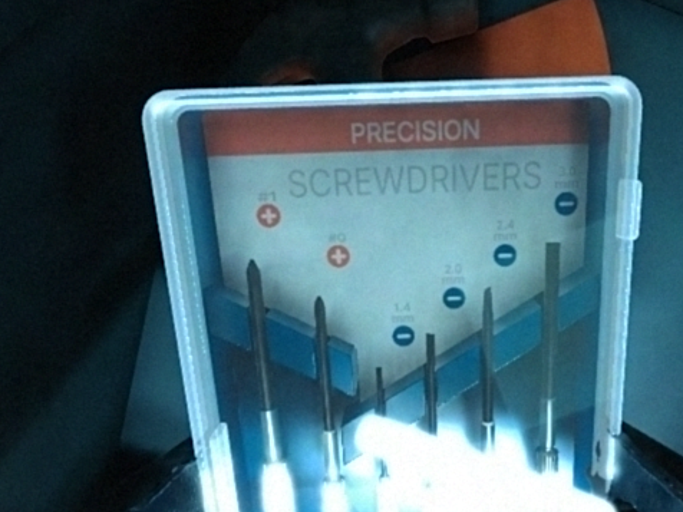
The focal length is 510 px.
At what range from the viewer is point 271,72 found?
11.4cm

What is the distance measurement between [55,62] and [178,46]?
0.04 meters

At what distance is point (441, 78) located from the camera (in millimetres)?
120

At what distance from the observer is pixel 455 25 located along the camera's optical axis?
108 millimetres

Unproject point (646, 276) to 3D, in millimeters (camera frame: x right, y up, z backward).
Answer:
(81, -5, -124)

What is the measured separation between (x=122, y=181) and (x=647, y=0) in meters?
0.13

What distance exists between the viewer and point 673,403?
0.13 meters

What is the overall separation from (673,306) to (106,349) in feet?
0.48

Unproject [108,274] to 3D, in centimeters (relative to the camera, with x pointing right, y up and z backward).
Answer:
(-5.0, -0.5, -12.2)

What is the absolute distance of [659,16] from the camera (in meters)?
0.11

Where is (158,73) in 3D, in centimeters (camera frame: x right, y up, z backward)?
(-3.7, 3.8, -11.7)

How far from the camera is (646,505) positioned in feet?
0.21

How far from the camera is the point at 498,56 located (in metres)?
0.12

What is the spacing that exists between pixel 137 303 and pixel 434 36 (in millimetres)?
98

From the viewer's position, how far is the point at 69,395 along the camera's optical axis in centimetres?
12.2

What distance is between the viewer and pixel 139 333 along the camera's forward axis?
147mm
